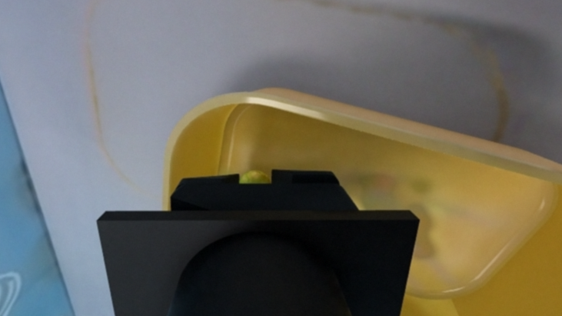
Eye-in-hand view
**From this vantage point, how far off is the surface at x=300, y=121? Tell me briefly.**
About 0.187 meters.

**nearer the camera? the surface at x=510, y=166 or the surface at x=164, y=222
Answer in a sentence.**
It's the surface at x=164, y=222.

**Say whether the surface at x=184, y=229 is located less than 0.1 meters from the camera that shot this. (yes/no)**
Yes.

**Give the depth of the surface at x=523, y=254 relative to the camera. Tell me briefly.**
Around 0.200 meters.

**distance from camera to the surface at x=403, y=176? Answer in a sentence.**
The camera is 0.195 meters from the surface at x=403, y=176.

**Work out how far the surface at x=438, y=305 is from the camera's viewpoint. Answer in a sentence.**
The camera is 0.234 meters from the surface at x=438, y=305.

